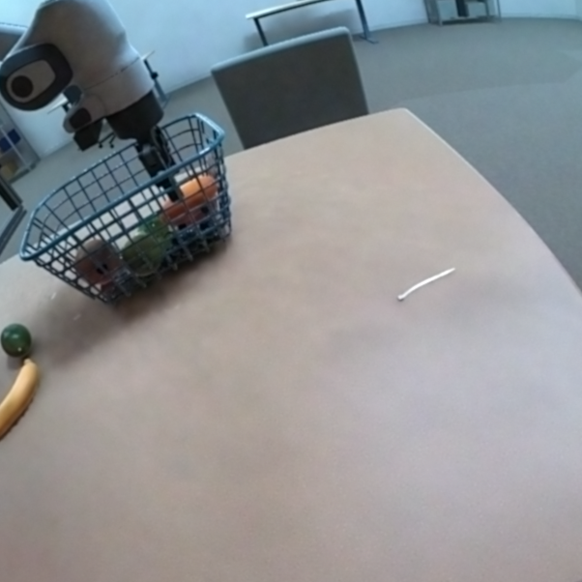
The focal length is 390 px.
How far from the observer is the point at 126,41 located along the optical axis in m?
0.393

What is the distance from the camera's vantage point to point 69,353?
0.554 meters

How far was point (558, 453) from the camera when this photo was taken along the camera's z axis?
281 millimetres

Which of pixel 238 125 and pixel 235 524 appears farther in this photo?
pixel 238 125

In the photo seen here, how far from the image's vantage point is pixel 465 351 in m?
0.383

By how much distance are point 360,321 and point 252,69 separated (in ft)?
2.756

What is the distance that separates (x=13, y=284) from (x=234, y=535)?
2.790 ft

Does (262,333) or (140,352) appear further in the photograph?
(140,352)

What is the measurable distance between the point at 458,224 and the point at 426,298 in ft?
0.481

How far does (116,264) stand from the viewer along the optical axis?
0.571 m

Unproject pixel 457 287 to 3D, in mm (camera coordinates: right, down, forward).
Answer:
(199, -8, 443)

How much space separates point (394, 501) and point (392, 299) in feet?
0.766

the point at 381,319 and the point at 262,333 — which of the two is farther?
the point at 262,333

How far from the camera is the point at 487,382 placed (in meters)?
0.352

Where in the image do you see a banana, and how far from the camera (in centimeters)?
(8, 416), 46.4 centimeters

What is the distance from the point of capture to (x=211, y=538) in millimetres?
311

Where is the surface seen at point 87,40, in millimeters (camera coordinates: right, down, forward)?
(-220, -300, 349)

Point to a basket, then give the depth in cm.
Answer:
(212,165), 50.0 cm

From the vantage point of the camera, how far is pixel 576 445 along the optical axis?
28.0 centimetres
